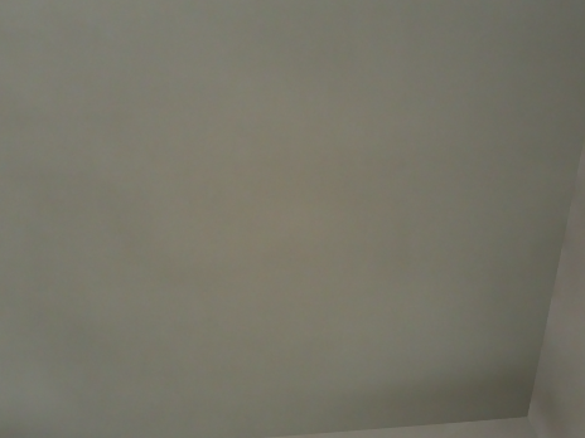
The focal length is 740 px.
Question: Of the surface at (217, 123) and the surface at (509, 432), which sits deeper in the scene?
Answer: The surface at (509, 432)

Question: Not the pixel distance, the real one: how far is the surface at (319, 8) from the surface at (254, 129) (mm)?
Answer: 24 mm

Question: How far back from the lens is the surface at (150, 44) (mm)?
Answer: 122 mm

